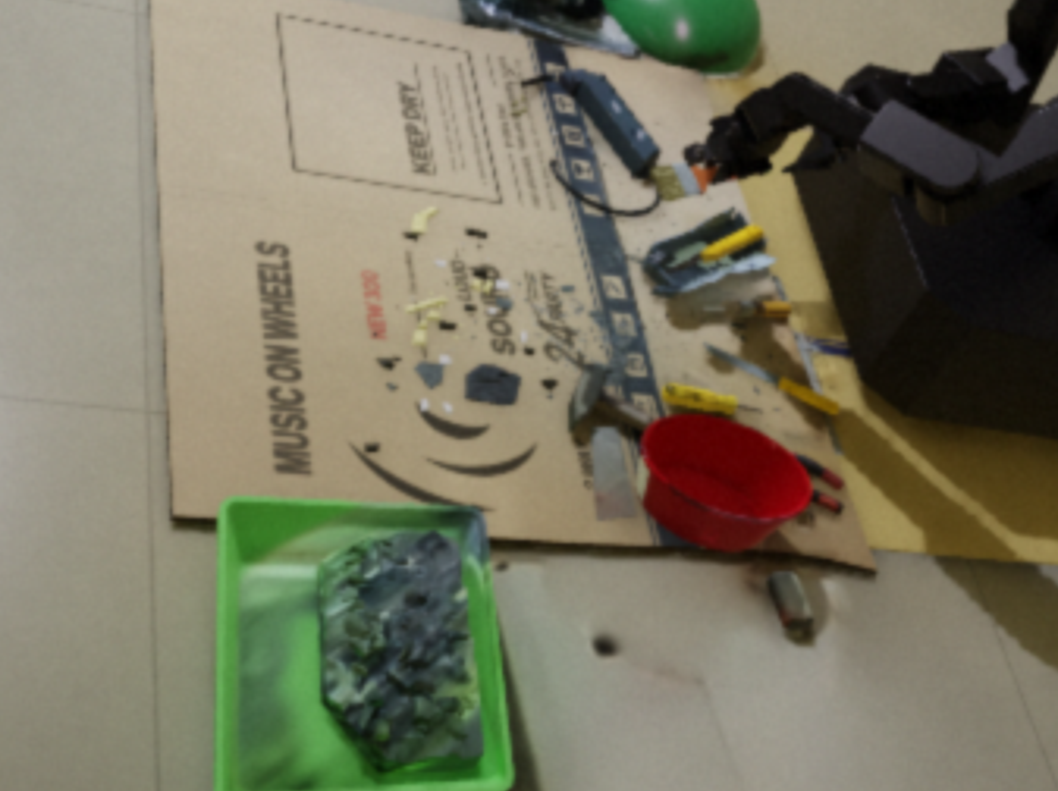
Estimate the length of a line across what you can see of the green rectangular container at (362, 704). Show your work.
Physical size ≈ 33.9 cm
Opposite edges: (217, 649), (499, 649)
Apparent size = 499 − 217 = 282 px
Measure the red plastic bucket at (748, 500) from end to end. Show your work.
Physical size ≈ 23.6 cm
Opposite edges: (641, 457), (801, 511)
Apparent size = √((801 − 641)² + (511 − 457)²) = 169 px
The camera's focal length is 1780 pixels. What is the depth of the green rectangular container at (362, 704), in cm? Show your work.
Distance from the camera = focal length × physical size ÷ apparent size = 1780 × 33.9 ÷ 282 = 214.0 cm
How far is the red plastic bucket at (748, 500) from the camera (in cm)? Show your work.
Distance from the camera = focal length × physical size ÷ apparent size = 1780 × 23.6 ÷ 169 = 248.6 cm
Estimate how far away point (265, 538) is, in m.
2.148
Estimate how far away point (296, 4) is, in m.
2.910
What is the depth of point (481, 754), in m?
2.031
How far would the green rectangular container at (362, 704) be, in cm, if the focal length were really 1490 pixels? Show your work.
Distance from the camera = focal length × physical size ÷ apparent size = 1490 × 33.9 ÷ 282 = 179.1 cm
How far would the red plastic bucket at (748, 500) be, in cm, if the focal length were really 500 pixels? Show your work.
Distance from the camera = focal length × physical size ÷ apparent size = 500 × 23.6 ÷ 169 = 69.8 cm
